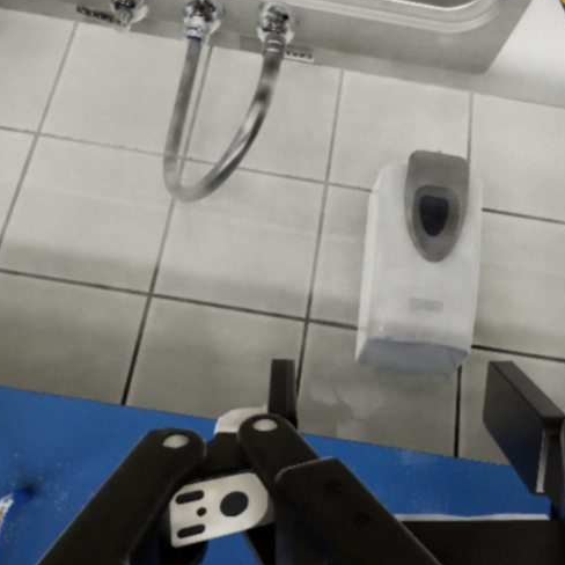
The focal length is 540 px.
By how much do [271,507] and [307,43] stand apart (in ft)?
2.558

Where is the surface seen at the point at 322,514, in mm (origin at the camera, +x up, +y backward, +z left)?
(-35, -83, -6)

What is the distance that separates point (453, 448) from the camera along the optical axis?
654 millimetres

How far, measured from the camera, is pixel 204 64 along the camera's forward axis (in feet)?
2.677

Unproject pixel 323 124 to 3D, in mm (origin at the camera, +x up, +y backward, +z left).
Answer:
(231, -794, -61)

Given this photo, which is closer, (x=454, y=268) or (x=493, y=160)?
(x=454, y=268)

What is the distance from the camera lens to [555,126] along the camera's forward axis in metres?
0.814

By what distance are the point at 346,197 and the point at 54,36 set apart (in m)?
0.495

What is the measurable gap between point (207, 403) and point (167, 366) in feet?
0.222

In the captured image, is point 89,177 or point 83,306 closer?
point 83,306

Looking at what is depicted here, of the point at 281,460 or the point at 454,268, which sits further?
the point at 454,268

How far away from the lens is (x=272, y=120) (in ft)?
2.596

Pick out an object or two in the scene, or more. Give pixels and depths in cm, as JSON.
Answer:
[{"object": "wall-mounted dispenser", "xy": [440, 200], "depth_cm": 63.8}, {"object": "faucet handle", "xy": [124, 19], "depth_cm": 72.5}, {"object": "faucet spout", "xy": [170, 173], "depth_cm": 64.5}]

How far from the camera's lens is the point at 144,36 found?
82.6 centimetres

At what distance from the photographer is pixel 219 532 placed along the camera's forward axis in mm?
113

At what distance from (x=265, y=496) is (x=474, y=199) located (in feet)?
2.031

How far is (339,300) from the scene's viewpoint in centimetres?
70.8

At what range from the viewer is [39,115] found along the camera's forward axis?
0.774m
